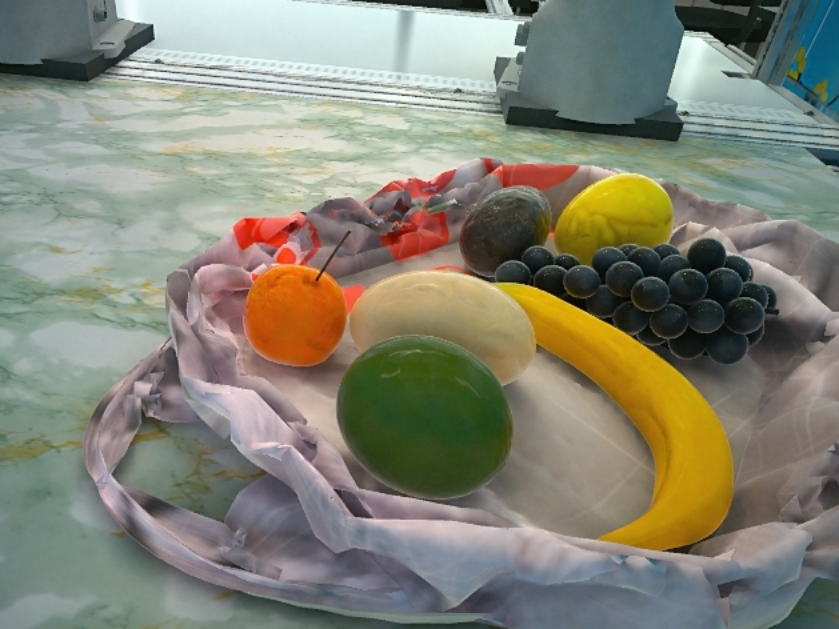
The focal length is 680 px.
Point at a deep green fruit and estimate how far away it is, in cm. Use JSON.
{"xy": [446, 445], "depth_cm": 25.5}
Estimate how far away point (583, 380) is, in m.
0.353
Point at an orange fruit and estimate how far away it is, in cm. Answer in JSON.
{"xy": [299, 296], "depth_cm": 32.2}
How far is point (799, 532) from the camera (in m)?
0.217
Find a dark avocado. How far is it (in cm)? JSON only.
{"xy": [510, 211], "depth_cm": 40.6}
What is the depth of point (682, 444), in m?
0.282
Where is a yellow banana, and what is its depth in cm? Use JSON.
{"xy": [706, 499], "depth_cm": 26.1}
